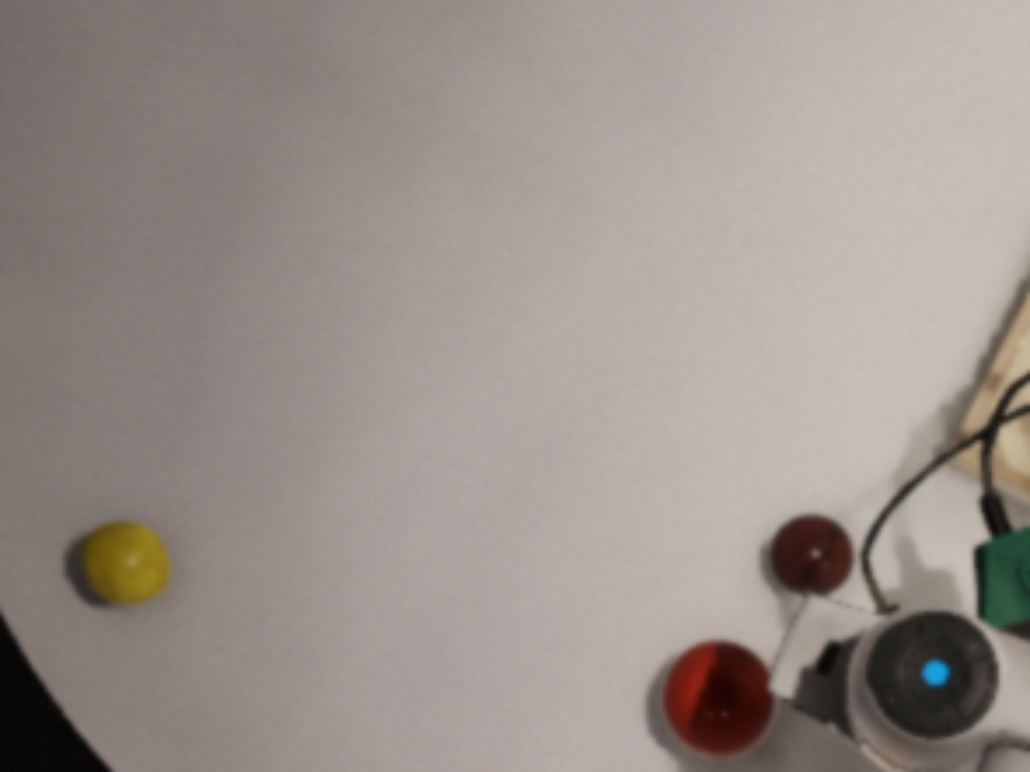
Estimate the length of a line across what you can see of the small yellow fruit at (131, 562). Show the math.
Real size ≈ 5.5 cm
Endpoints: (81, 562), (166, 562)
Apparent size = 166 - 81 = 85 px
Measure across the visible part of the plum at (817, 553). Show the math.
Real size ≈ 5.5 cm
Endpoints: (768, 553), (855, 553)
Apparent size = 855 - 768 = 87 px
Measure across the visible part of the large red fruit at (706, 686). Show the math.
Real size ≈ 7.3 cm
Endpoints: (677, 657), (760, 739)
Apparent size = sqrt((760 - 677)^2 + (739 - 657)^2) = 117 px
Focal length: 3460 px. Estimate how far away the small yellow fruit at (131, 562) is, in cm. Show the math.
Distance from the camera = focal length * real size / apparent size = 3460 * 5.5 / 85 = 223.9 cm
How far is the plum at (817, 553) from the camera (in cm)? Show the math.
Distance from the camera = focal length * real size / apparent size = 3460 * 5.5 / 87 = 218.7 cm
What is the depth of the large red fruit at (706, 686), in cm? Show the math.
Distance from the camera = focal length * real size / apparent size = 3460 * 7.3 / 117 = 215.9 cm
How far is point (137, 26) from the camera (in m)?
2.33
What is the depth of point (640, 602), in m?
2.23
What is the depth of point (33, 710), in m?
3.00
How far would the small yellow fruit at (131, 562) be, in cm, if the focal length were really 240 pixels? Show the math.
Distance from the camera = focal length * real size / apparent size = 240 * 5.5 / 85 = 15.5 cm
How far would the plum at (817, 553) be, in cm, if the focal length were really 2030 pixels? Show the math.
Distance from the camera = focal length * real size / apparent size = 2030 * 5.5 / 87 = 128.3 cm
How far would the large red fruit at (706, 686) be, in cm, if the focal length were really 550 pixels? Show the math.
Distance from the camera = focal length * real size / apparent size = 550 * 7.3 / 117 = 34.3 cm
